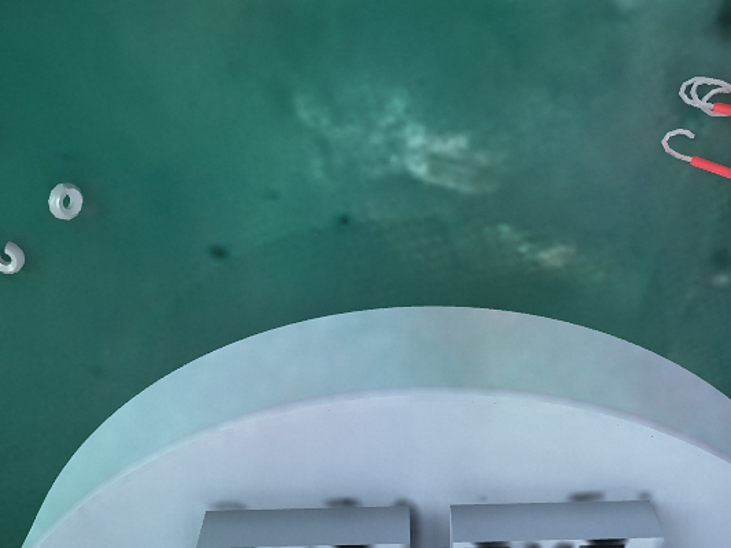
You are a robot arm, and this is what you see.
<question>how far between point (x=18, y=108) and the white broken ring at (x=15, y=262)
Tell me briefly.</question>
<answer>My estimate is 2.7 cm.</answer>
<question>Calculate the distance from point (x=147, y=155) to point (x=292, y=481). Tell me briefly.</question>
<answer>Around 7.5 cm, point to point.</answer>
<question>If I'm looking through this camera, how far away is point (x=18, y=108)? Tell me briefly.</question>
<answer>About 13.9 cm.</answer>
